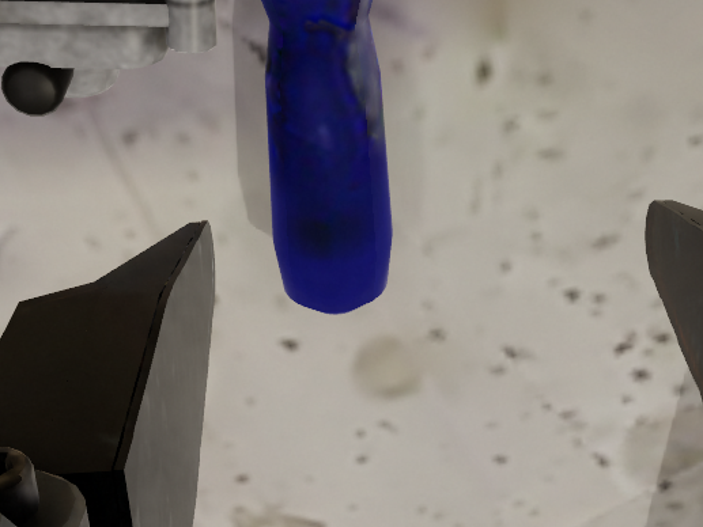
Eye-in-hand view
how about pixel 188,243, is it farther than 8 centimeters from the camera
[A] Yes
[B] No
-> [A] Yes
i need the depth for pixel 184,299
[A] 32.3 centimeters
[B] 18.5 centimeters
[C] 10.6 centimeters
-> [C] 10.6 centimeters
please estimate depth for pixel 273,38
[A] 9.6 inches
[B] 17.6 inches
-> [A] 9.6 inches
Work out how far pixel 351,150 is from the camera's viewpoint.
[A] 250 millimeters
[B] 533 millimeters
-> [A] 250 millimeters
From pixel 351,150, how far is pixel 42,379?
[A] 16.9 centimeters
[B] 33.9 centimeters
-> [A] 16.9 centimeters
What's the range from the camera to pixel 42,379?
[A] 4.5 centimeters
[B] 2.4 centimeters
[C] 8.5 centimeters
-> [C] 8.5 centimeters
